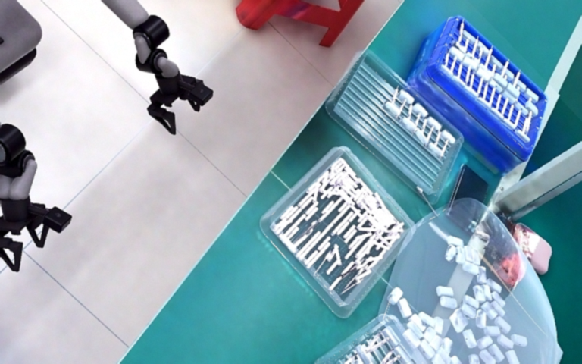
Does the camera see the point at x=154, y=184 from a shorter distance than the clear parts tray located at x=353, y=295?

No.

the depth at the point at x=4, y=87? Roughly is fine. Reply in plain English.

The point at x=4, y=87 has a depth from the camera of 2.5 m.

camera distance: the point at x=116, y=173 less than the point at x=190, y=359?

No.

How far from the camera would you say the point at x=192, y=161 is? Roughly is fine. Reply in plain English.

The estimated depth of the point at x=192, y=161 from the camera is 2.7 m.

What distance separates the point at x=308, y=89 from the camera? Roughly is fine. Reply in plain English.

From the lens, the point at x=308, y=89 is about 3.1 m away.

